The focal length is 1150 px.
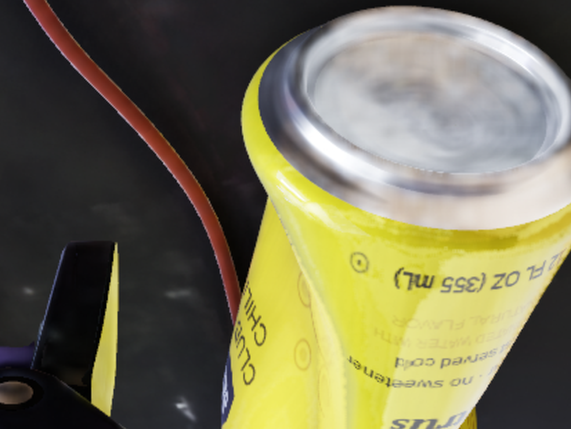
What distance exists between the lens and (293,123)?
19.3 cm

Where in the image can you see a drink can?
(353,332)

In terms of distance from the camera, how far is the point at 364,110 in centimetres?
20.7

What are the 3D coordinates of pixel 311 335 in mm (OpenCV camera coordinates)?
(5, 25, 238)

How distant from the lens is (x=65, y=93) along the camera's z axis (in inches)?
9.81

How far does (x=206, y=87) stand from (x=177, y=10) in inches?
0.78

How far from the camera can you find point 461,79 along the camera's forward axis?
0.215 m

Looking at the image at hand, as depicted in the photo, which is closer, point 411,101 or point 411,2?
point 411,101

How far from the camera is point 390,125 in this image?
0.678 ft

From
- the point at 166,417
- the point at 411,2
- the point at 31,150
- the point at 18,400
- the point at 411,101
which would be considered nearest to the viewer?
the point at 18,400

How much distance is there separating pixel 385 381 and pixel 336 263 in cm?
2.2

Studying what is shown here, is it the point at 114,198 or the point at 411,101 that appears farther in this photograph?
the point at 114,198

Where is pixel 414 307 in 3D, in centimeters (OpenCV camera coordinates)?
(2.1, 1.5, 18.7)

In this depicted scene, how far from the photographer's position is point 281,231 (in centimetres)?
24.8

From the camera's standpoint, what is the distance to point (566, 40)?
0.243 meters

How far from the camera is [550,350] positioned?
30.0 cm

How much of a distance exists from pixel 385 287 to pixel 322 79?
4.2 cm

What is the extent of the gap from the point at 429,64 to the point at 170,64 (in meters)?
0.059
